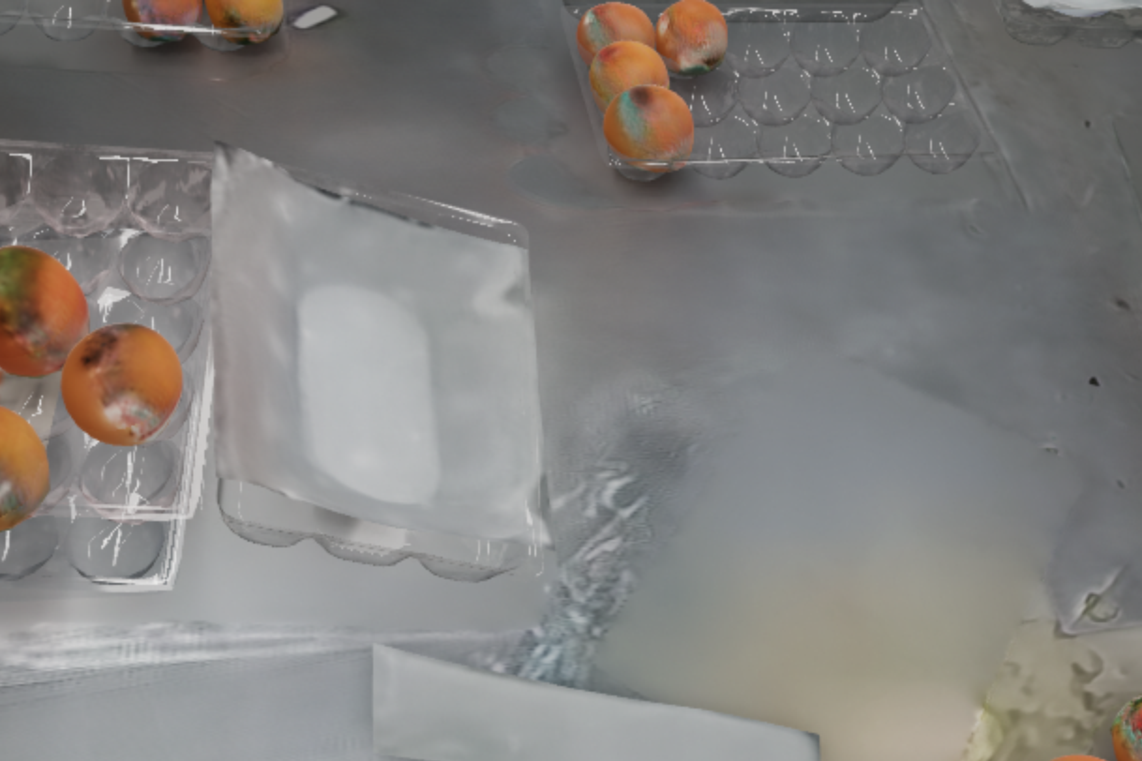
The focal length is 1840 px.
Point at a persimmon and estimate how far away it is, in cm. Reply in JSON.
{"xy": [666, 120], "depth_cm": 99.6}
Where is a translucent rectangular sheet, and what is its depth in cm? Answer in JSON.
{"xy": [426, 418], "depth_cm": 86.9}
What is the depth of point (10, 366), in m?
0.800
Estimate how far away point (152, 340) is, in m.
0.774
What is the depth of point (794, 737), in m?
0.787
